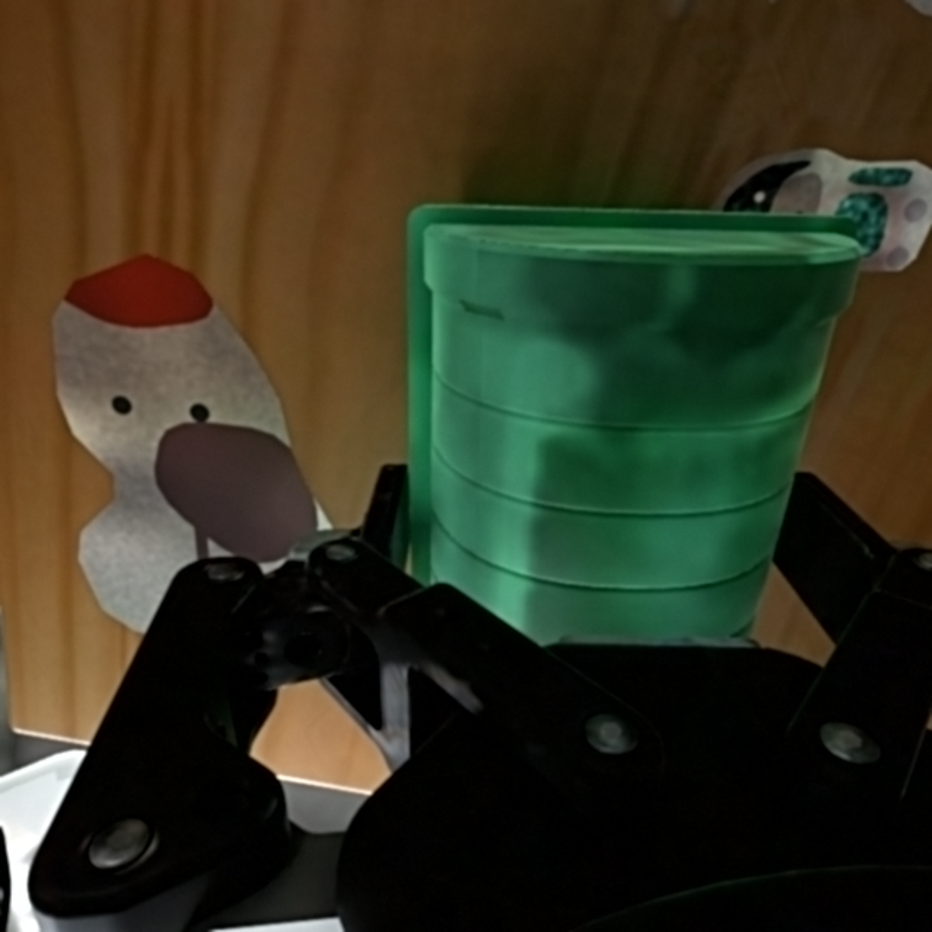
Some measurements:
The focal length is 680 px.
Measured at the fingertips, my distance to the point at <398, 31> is 12.3 cm.
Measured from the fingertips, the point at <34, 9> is 18.2 cm away.
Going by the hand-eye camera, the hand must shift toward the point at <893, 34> up.
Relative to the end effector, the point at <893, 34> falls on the right.
